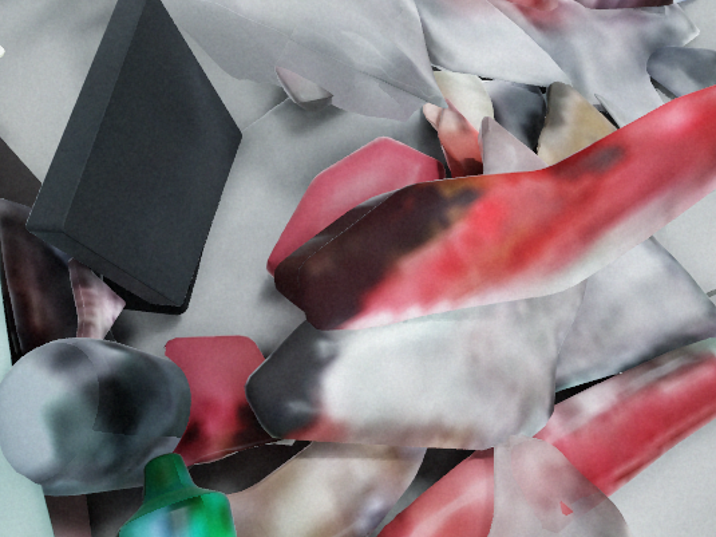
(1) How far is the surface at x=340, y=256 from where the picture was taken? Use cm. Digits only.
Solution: 15.6
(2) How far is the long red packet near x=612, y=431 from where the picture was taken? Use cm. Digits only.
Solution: 17.1
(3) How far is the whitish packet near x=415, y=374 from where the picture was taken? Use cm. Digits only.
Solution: 15.1
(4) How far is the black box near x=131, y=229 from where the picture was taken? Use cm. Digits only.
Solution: 17.4
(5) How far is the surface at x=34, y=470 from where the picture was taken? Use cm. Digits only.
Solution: 12.8
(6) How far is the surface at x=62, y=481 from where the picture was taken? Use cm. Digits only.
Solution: 13.1
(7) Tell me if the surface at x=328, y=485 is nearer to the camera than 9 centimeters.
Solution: no
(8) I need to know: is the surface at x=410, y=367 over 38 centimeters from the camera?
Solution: no
